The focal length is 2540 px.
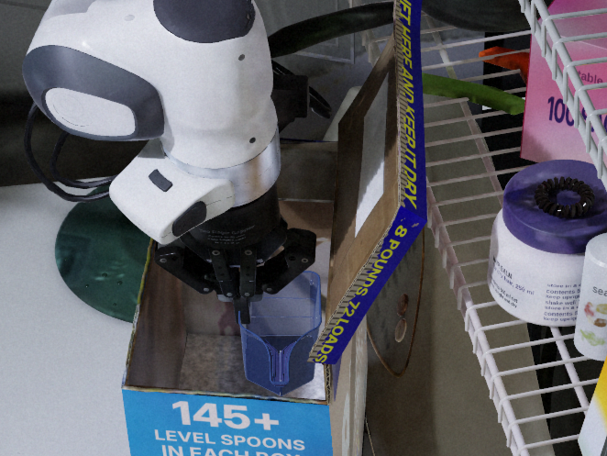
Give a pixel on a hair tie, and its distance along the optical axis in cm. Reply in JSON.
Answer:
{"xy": [543, 189], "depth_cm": 183.8}

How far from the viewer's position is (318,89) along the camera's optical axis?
3950 mm

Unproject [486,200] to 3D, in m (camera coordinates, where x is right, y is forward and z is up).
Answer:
(0.162, 2.241, 0.024)

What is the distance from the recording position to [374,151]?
6.440ft

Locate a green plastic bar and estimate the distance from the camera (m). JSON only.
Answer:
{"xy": [429, 85], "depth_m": 2.099}

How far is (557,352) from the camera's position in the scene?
306.1 cm

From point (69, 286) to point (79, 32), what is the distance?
0.62 m

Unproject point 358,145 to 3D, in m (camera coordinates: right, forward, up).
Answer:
(0.044, 2.028, 0.066)

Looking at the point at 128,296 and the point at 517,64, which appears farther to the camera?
the point at 128,296

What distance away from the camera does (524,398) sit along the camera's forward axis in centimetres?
213.5

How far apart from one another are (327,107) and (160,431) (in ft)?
0.95

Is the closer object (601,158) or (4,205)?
(601,158)

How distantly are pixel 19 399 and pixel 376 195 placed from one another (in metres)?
0.51

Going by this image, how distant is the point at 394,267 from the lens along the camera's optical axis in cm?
182.9

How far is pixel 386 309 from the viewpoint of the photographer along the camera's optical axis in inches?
89.07

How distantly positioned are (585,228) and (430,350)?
1.192 feet

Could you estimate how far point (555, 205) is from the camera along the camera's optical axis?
1821 millimetres

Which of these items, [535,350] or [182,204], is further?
[535,350]

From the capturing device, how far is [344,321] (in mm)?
1859
